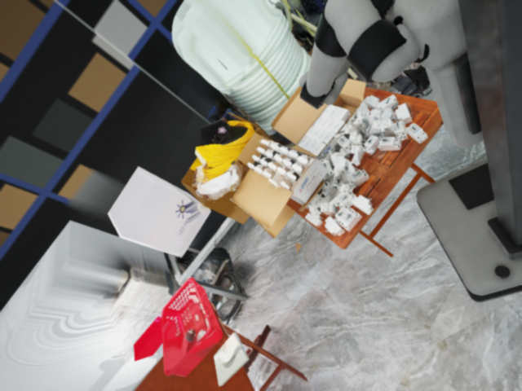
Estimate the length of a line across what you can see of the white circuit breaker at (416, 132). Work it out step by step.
True span: about 6.9 cm
Opposite edges: (409, 126), (425, 140)
Span in pixels = sqrt((425 - 409)^2 + (140 - 126)^2) = 21 px
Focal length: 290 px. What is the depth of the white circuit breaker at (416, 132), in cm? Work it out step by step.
Distance from the camera = focal length * true span / span in pixels = 290 * 6.9 / 21 = 95.3 cm
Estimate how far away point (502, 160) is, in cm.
60.3
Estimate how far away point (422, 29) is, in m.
0.484
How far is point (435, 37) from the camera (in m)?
0.491
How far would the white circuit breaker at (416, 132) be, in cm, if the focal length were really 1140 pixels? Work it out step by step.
Distance from the camera = focal length * true span / span in pixels = 1140 * 6.9 / 21 = 374.6 cm
